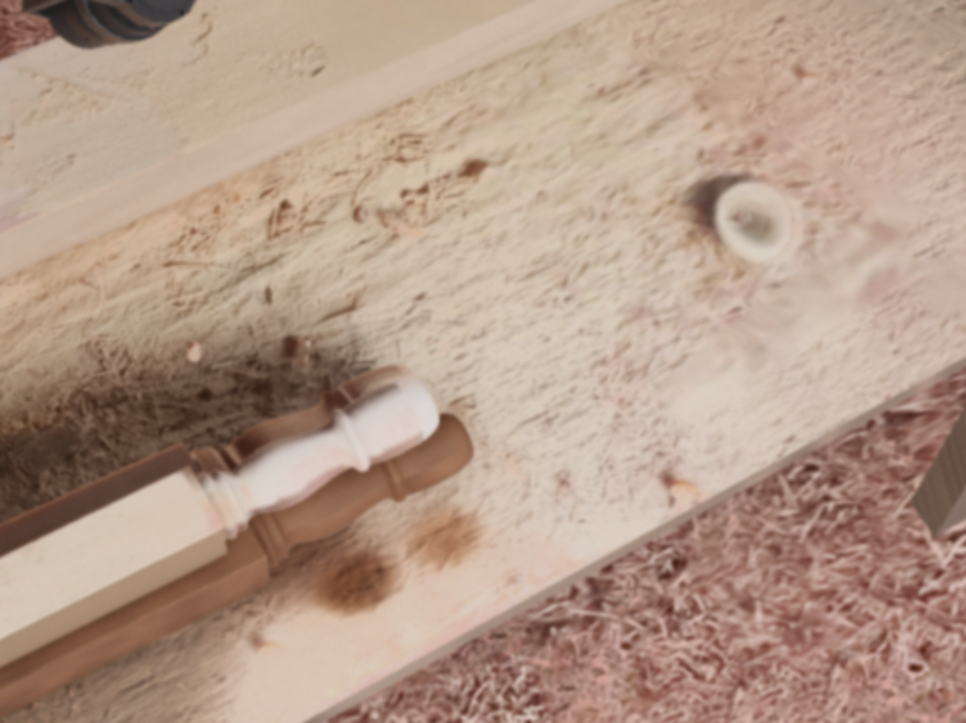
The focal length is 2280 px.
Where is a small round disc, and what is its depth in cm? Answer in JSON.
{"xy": [709, 218], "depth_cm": 233.4}
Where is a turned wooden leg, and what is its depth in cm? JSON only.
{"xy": [434, 464], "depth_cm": 212.2}
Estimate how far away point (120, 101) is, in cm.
220.3
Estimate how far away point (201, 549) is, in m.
1.995
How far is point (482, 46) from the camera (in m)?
2.338
